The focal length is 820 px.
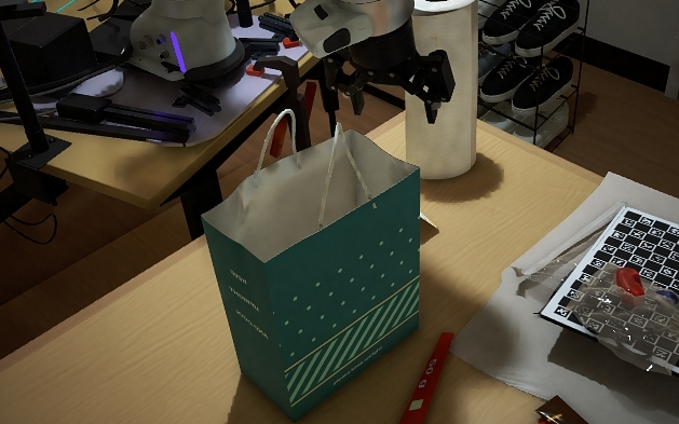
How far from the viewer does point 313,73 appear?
164.6 centimetres

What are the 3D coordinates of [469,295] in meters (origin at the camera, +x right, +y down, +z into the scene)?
(0.174, 0.112, 1.106)

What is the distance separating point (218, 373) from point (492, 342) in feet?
1.14

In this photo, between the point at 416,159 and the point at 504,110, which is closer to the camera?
the point at 416,159

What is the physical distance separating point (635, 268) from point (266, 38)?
0.88m

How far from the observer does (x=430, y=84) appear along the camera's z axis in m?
0.97

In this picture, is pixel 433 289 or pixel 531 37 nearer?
pixel 433 289

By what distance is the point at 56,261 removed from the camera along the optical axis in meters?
2.39

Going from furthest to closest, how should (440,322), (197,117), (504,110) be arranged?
(504,110) → (197,117) → (440,322)

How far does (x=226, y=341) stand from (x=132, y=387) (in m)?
0.13

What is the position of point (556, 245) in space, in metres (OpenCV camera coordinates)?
(0.306, 0.047, 1.163)

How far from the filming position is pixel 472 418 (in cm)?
95.7

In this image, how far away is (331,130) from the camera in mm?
1753

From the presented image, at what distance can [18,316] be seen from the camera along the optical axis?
223.2cm

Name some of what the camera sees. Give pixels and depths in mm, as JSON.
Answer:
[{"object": "green paper bag", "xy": [335, 240], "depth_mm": 850}, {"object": "clear plastic bag", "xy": [633, 330], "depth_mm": 939}, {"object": "brown wrapper", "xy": [554, 410], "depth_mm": 939}]

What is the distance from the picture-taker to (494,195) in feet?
4.13

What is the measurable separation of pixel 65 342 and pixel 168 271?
174 mm

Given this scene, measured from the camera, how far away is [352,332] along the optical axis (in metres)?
0.96
